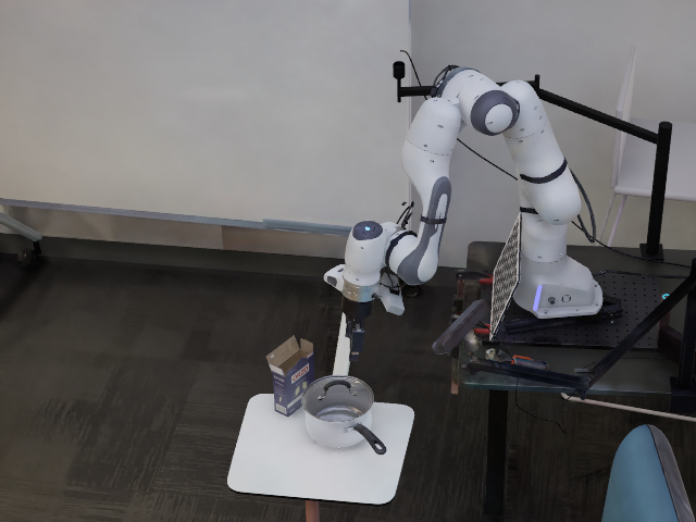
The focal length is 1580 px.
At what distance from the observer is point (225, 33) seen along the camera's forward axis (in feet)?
14.89

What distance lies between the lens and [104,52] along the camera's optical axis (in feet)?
15.28

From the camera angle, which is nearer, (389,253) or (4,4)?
(389,253)

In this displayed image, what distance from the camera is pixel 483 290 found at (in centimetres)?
407.3

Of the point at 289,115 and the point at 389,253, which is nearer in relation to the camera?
the point at 389,253

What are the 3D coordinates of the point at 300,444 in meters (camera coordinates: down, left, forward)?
(0.445, 0.115, 3.832)

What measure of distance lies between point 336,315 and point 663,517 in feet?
6.75

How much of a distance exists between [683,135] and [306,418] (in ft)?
5.16

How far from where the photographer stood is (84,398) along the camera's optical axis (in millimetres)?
4959

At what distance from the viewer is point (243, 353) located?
5119 millimetres

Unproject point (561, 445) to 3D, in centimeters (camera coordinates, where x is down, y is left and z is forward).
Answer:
(55.1, -63.9, 472.1)

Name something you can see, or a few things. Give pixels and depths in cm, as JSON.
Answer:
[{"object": "clear glass pot lid", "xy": [332, 400], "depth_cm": 378.9}, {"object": "checkerboard calibration board", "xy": [506, 268], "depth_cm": 395.9}, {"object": "saucepan", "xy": [327, 435], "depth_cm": 378.2}, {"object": "orzo pasta box", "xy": [286, 367], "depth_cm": 390.9}]

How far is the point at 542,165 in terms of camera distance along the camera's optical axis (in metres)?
3.67

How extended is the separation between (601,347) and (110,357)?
1872 millimetres

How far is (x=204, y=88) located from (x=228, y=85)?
0.08m

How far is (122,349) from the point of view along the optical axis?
5.16m

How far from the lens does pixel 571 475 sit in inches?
181.60
